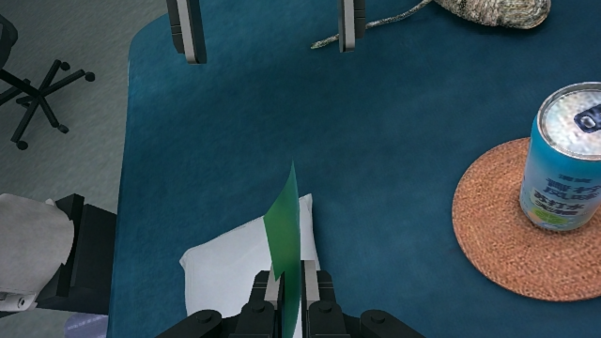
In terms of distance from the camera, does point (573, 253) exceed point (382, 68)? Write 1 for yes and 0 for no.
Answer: 0
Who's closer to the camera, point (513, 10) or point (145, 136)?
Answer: Point (513, 10)
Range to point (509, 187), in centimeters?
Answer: 36.2 cm
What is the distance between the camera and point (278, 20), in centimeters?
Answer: 62.7 cm
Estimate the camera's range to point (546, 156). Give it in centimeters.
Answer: 23.3 cm
